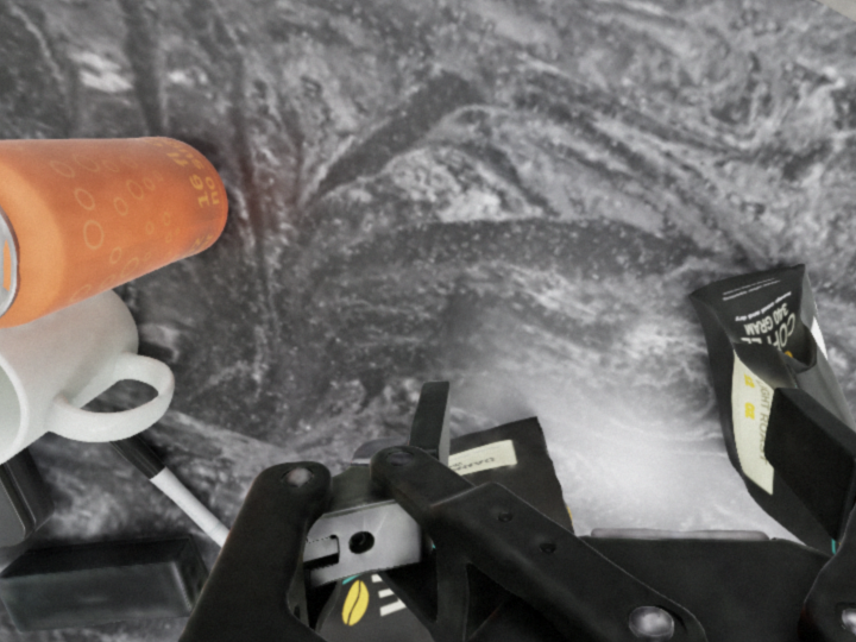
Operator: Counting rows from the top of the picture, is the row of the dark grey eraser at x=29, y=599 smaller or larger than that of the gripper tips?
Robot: Larger
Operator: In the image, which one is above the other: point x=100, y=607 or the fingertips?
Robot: The fingertips
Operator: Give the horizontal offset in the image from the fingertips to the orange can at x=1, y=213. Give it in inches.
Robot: 7.3 inches to the left
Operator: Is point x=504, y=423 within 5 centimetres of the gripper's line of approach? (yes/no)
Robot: No
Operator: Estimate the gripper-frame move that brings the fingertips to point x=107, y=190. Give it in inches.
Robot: 7.2 inches to the left; 2.1 inches up; 2.6 inches forward
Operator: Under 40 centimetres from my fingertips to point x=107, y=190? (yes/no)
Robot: Yes
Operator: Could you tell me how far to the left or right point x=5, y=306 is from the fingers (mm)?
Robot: 191 millimetres to the left
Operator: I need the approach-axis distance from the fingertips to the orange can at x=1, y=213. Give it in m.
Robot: 0.020 metres
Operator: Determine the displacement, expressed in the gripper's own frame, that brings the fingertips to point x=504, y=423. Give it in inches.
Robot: 0.9 inches to the left; 4.2 inches down; 7.1 inches forward
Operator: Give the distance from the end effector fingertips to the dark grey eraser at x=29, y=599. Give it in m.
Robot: 0.435 metres
